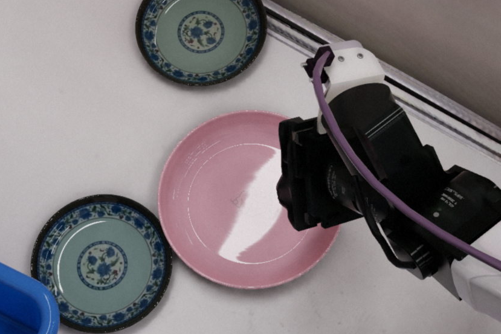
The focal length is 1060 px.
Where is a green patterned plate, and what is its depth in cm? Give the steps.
Position in the image: (195, 40)
Opposite edges: (135, 26), (267, 26)
Span in the image = 267 - 135 = 132 px
Physical span ≈ 15.0 cm
Depth = focal length × physical span / span in the image = 1060 × 15.0 / 132 = 120.5 cm
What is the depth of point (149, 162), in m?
1.171
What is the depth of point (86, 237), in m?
1.140
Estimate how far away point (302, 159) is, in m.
0.918
